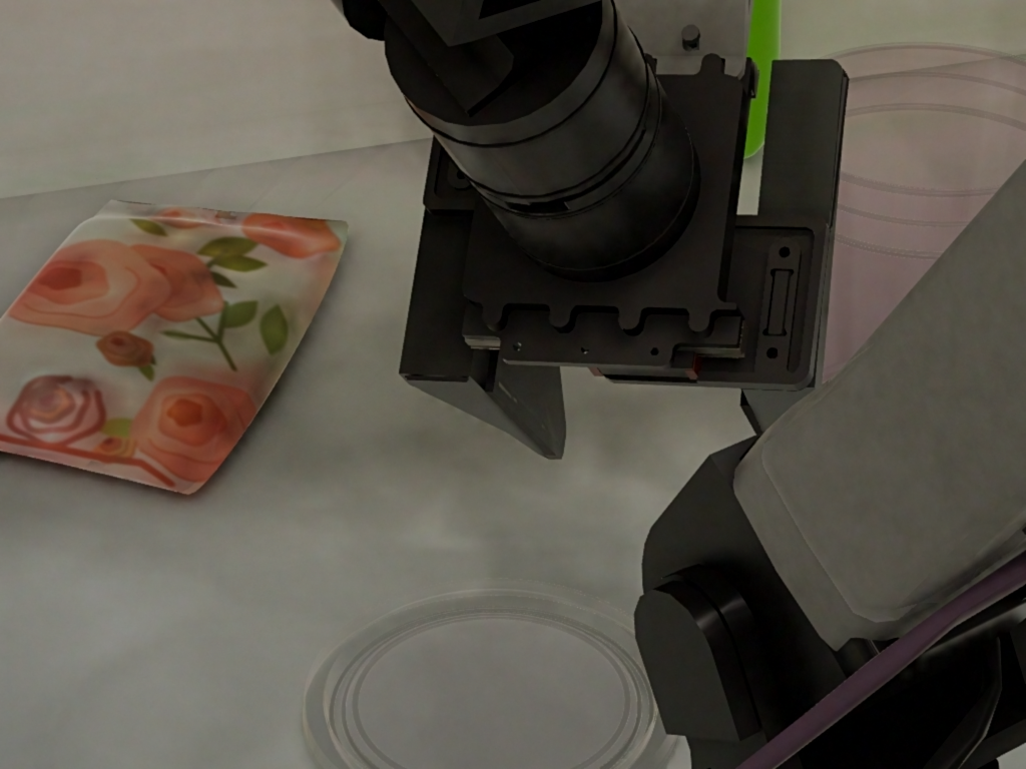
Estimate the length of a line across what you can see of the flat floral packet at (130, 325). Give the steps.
True size ~ 10.5 cm
Opposite edges: (16, 299), (287, 362)
Size in pixels = sqrt((287 - 16)**2 + (362 - 299)**2) = 278 px
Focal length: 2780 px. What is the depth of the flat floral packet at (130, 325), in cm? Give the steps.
Distance = focal length * true size / size in pixels = 2780 * 10.5 / 278 = 105.0 cm
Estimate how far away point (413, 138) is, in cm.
114.2
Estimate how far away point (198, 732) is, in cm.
82.6
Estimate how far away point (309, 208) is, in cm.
109.4
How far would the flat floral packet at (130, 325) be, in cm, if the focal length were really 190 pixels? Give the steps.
Distance = focal length * true size / size in pixels = 190 * 10.5 / 278 = 7.2 cm
